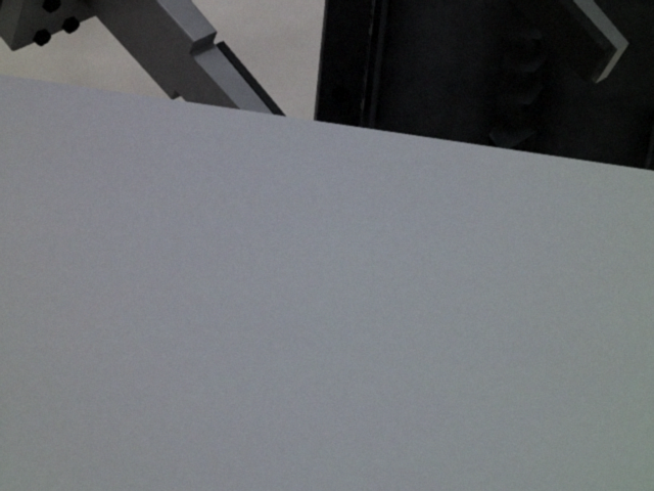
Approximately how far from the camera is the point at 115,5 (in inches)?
17.42

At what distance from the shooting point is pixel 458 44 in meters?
0.720

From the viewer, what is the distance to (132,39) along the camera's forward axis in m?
0.444

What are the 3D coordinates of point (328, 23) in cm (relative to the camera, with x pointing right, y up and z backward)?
(0.1, 7.6, -68.5)

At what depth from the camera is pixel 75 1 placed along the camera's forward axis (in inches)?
17.70

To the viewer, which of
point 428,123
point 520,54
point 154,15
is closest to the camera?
point 154,15

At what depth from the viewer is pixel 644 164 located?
729 millimetres

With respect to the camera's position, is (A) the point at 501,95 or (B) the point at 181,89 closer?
(B) the point at 181,89

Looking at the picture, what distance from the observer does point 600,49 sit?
1.538 ft

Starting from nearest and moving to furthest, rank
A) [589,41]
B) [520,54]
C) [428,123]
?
1. [589,41]
2. [520,54]
3. [428,123]

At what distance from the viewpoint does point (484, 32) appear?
716 mm

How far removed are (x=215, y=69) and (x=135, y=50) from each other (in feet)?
0.080

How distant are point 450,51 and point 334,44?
5.4 cm

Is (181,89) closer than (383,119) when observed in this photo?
Yes

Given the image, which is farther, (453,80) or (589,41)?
(453,80)

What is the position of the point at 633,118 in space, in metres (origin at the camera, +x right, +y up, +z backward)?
(0.111, 0.046, -0.723)

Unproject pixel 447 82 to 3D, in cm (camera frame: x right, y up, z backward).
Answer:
(4.4, 5.9, -72.7)

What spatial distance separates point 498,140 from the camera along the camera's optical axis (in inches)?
27.57

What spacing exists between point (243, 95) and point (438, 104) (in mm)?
309

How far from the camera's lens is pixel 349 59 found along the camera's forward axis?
69.0cm

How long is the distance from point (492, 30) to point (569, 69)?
0.031 meters
